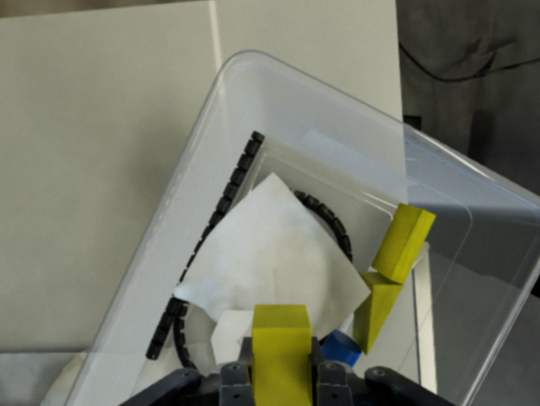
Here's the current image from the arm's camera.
shallower of the yellow rectangular block @ (408, 246) and the point at (282, 342): the point at (282, 342)
the black segmented tube @ (314, 203) depth from viewpoint: 26.9 cm
the white napkin @ (280, 270) distance from lens: 27.9 cm
the point at (53, 73) camera depth: 27.1 cm
depth to the black segmented rod @ (244, 164): 26.5 cm
